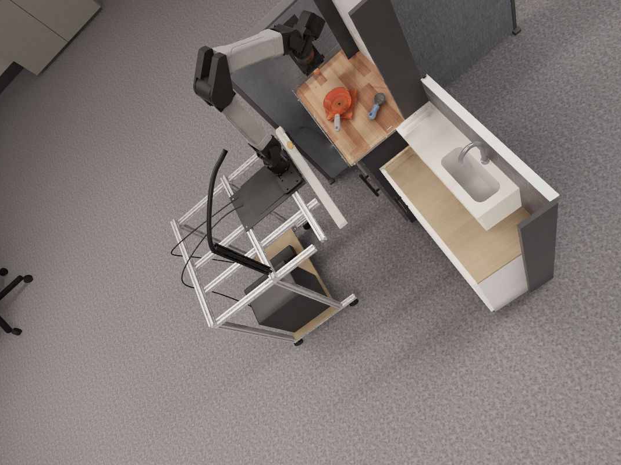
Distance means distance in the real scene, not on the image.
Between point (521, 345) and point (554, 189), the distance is 0.58 m.
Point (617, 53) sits 1.57 m from the camera.
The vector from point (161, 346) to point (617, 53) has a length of 2.40 m.
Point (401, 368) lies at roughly 1.58 m from the camera.
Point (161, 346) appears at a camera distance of 2.19 m.
